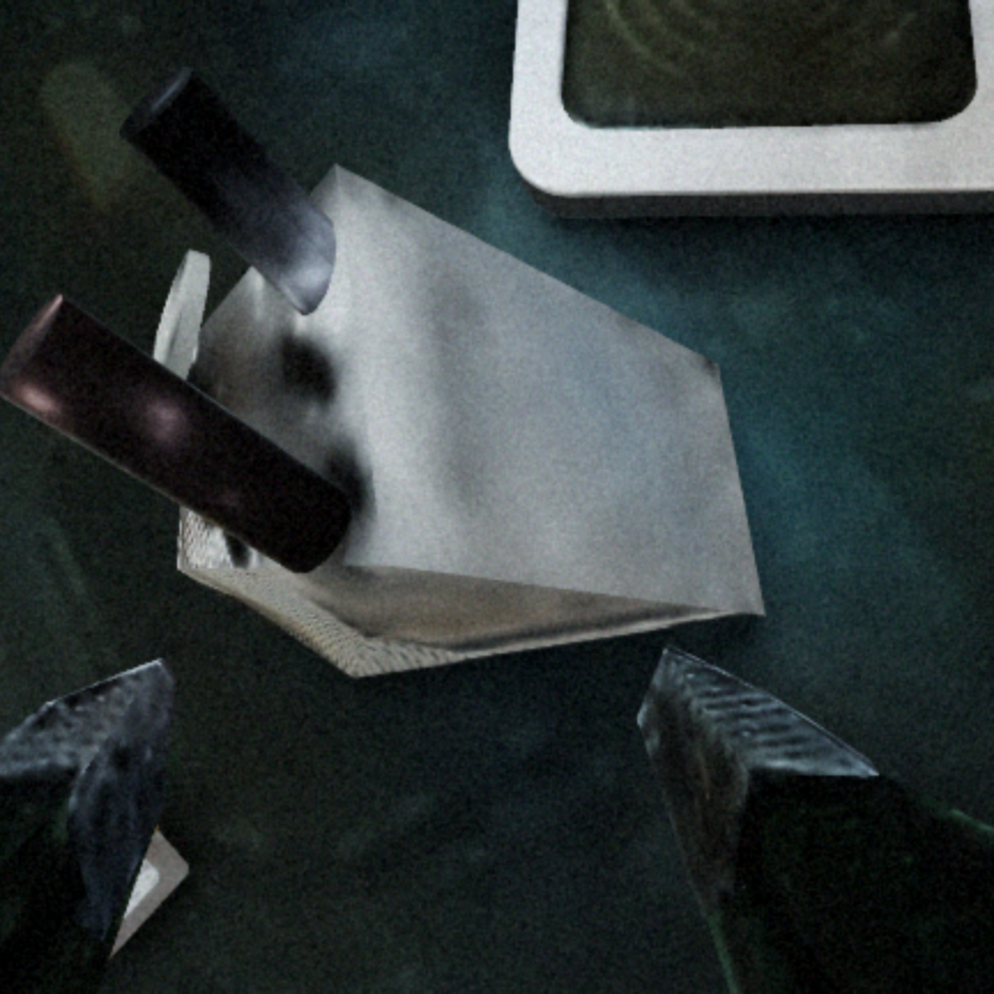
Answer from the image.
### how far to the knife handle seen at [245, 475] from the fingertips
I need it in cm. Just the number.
5

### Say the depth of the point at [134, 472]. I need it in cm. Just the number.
14

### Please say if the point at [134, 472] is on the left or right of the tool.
left

